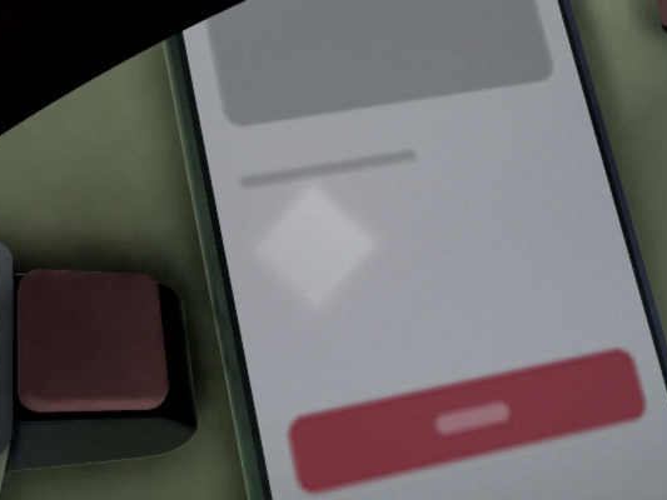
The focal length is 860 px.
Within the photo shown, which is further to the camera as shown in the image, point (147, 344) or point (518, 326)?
point (518, 326)

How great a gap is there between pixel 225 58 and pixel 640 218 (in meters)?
0.08

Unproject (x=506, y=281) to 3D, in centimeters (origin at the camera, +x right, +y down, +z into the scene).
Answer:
(3.0, 0.6, 14.9)

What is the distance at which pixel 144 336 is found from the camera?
0.411 ft

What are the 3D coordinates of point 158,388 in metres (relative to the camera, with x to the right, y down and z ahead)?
(-0.025, 0.020, 0.121)

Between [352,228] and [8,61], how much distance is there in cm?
12.8

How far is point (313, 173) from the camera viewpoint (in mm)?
148

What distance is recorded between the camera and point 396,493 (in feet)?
0.45

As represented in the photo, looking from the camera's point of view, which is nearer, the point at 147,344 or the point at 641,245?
the point at 147,344

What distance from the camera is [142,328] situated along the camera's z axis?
0.13 metres

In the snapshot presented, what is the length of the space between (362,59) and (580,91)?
1.61 inches

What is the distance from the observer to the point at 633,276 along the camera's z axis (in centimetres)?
15.2

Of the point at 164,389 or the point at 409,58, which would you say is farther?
the point at 409,58

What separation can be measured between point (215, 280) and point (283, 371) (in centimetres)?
1.9

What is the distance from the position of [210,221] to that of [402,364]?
1.57 inches

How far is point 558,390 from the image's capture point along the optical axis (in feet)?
0.48

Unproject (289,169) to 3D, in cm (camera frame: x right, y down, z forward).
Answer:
(-0.8, -1.4, 14.7)

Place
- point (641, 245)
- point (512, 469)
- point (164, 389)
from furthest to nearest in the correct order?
1. point (641, 245)
2. point (512, 469)
3. point (164, 389)

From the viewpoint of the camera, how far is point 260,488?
0.14m

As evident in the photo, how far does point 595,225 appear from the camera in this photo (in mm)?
153

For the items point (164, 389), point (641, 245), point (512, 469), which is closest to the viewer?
point (164, 389)

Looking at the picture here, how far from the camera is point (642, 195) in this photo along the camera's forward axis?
16.7 centimetres

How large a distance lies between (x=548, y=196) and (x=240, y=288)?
57 mm
